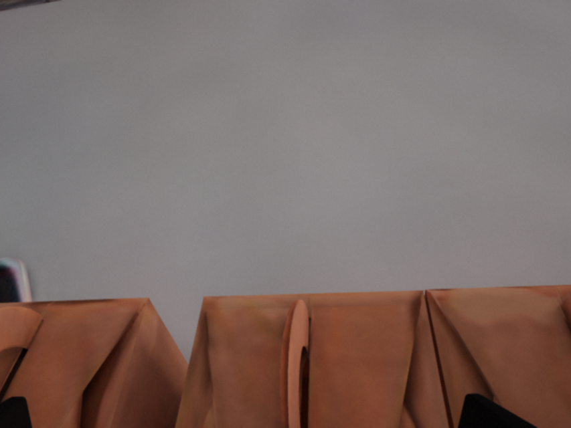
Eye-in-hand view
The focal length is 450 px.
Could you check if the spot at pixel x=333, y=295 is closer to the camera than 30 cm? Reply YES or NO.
YES
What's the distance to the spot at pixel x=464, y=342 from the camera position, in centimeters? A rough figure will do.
Maybe 17 cm.
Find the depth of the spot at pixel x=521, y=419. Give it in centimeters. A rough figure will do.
The spot at pixel x=521, y=419 sits about 9 cm away.
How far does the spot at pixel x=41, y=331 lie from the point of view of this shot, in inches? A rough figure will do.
Roughly 8 in from the viewpoint.
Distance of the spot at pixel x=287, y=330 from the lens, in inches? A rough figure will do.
I'd say 6 in.
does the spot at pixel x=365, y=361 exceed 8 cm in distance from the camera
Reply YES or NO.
YES
